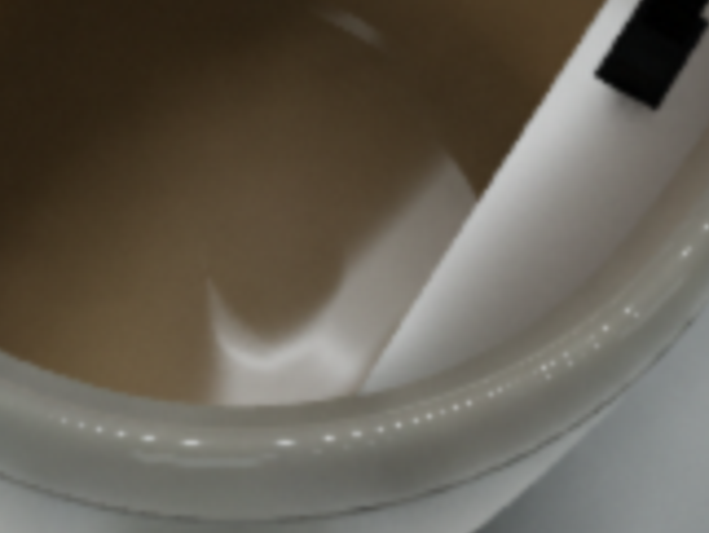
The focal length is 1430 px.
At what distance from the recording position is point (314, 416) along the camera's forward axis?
0.118 m

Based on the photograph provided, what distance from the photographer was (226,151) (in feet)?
0.889

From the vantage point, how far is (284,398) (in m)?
0.255

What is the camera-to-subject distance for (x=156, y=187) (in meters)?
0.267

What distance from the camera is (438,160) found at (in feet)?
0.898

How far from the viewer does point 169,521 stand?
0.122 m

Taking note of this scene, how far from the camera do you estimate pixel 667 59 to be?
136mm

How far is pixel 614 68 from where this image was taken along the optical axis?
0.133m

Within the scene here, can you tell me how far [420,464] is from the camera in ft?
0.384
